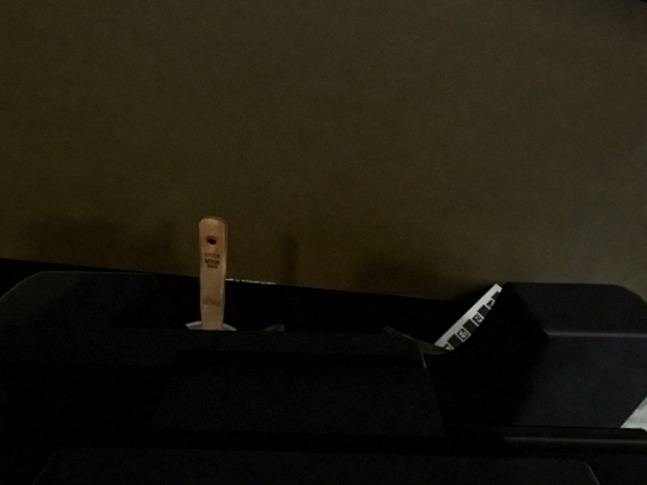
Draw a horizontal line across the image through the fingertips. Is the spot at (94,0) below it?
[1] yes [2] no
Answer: [2] no
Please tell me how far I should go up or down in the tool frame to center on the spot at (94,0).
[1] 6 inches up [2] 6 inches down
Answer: [1] 6 inches up
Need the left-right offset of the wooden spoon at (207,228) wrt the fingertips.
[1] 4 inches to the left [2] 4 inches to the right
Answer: [1] 4 inches to the left
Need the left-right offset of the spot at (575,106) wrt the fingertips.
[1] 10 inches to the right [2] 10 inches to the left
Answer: [1] 10 inches to the right
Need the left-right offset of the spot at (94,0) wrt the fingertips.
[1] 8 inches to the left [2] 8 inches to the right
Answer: [1] 8 inches to the left
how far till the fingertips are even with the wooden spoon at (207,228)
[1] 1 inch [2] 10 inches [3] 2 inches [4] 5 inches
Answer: [4] 5 inches
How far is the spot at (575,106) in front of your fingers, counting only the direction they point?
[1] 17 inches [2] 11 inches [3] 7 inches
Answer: [2] 11 inches
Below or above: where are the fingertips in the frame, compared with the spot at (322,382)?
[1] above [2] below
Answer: [1] above
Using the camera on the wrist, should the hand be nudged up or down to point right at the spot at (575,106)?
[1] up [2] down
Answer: [1] up
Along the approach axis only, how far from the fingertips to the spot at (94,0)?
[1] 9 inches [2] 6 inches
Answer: [1] 9 inches
